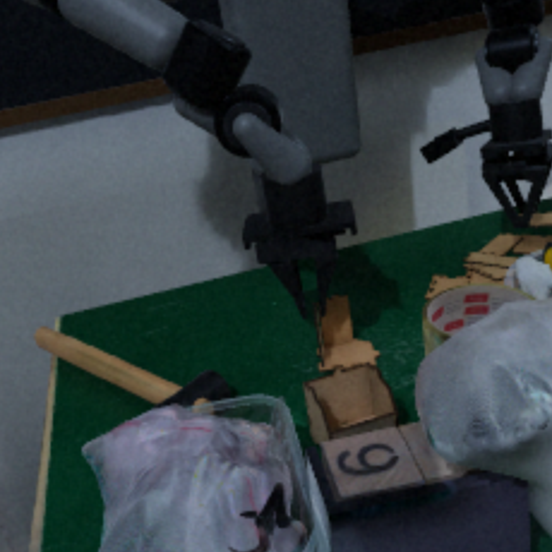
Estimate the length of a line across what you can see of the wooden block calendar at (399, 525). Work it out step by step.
Physical span: about 12.8 cm
Edge pixels: (324, 525), (530, 525)
Apparent span = 530 - 324 = 206 px
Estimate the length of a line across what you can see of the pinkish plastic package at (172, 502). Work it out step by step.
Physical span: about 12.7 cm
Edge pixels: (105, 518), (290, 476)
Apparent span = sqrt((290 - 105)^2 + (518 - 476)^2) = 190 px
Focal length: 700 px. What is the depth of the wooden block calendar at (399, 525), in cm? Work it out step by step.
Distance from the camera = focal length * physical span / apparent span = 700 * 12.8 / 206 = 43.5 cm
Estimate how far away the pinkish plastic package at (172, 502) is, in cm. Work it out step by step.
Distance from the camera = focal length * physical span / apparent span = 700 * 12.7 / 190 = 46.8 cm
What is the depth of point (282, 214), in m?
0.62
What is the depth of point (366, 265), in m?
0.88
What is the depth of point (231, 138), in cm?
60.0
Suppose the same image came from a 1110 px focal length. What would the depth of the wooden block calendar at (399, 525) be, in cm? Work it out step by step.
Distance from the camera = focal length * physical span / apparent span = 1110 * 12.8 / 206 = 69.0 cm
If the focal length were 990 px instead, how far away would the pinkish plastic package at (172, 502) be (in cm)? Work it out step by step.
Distance from the camera = focal length * physical span / apparent span = 990 * 12.7 / 190 = 66.2 cm
